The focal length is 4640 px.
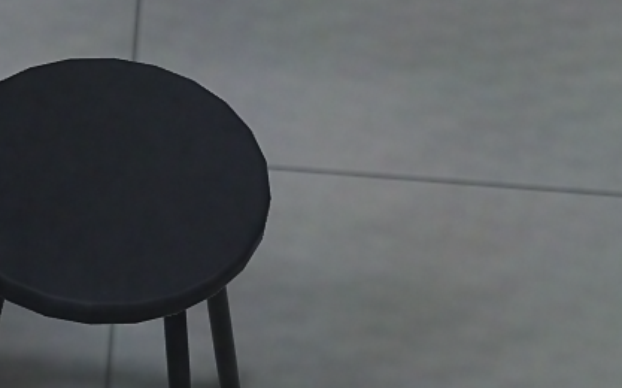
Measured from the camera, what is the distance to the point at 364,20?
16.954ft

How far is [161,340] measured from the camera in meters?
4.84

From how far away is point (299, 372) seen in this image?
4831 mm

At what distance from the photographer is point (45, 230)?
14.186 feet

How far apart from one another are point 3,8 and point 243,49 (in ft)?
0.89

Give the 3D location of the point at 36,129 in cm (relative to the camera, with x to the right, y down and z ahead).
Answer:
(-26.1, -6.2, 440.6)

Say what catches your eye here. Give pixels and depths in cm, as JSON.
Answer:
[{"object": "stool", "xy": [134, 144], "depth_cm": 440.3}]

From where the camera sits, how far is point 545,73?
5136mm

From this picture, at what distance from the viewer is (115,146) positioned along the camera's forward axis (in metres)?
4.40

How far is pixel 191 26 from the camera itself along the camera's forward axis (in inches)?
202.42

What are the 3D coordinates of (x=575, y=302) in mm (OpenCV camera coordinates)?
(279, 115, 4923)

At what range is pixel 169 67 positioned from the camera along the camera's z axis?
5.10 m
